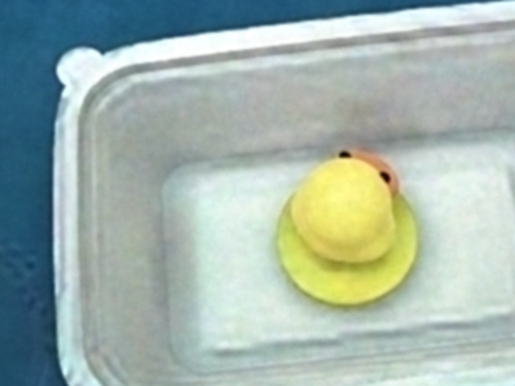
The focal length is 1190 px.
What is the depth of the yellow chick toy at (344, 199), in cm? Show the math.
True size ≈ 3.7 cm
Edge pixels: (339, 260), (349, 150)
Apparent size = √((349 - 339)² + (260 - 150)²) = 110 px
Depth = focal length · true size / apparent size = 1190 · 3.7 / 110 = 40.0 cm
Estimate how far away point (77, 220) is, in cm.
36.3
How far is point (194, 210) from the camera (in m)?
0.418
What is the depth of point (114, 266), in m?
0.376
